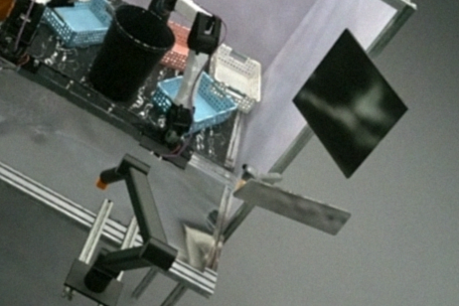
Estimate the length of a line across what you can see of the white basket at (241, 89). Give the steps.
Actual span ≈ 24.4 cm
Opposite edges: (209, 64), (260, 92)
Apparent span = √((260 - 209)² + (92 - 64)²) = 58 px
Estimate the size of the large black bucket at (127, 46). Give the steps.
Actual span ≈ 34.3 cm
Opposite edges: (95, 89), (155, 13)
Apparent span = √((155 - 95)² + (89 - 13)²) = 97 px
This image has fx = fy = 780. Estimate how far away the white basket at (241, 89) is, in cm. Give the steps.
Distance from the camera = focal length × actual span / apparent span = 780 × 24.4 / 58 = 328.1 cm
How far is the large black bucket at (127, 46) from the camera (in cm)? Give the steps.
Distance from the camera = focal length × actual span / apparent span = 780 × 34.3 / 97 = 275.8 cm
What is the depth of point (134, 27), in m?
2.804
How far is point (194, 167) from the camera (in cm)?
272.6
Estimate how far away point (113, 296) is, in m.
2.084
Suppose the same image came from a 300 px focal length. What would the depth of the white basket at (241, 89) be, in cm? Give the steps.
Distance from the camera = focal length × actual span / apparent span = 300 × 24.4 / 58 = 126.2 cm
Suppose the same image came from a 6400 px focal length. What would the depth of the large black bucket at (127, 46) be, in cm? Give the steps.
Distance from the camera = focal length × actual span / apparent span = 6400 × 34.3 / 97 = 2263.1 cm
